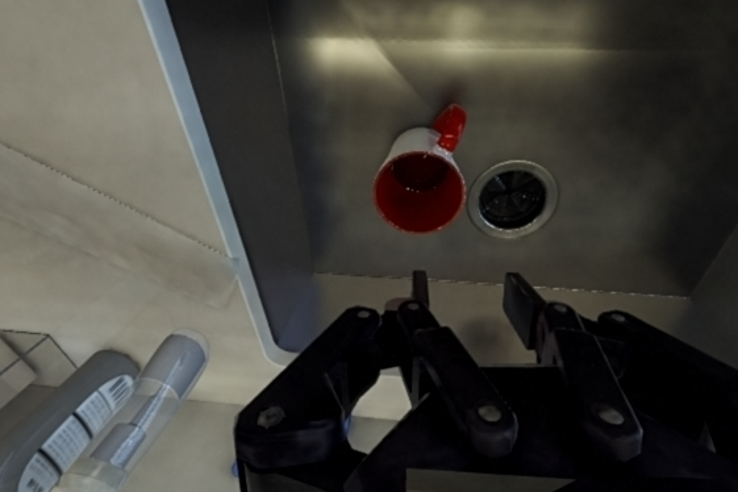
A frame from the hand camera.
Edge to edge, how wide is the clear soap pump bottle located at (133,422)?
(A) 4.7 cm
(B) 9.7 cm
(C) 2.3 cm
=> A
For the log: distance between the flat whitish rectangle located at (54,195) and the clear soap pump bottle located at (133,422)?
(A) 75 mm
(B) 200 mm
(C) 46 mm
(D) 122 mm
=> B
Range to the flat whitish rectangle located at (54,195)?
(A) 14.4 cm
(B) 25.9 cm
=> B
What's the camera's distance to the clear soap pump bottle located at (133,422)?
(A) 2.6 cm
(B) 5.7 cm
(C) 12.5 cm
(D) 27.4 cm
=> D
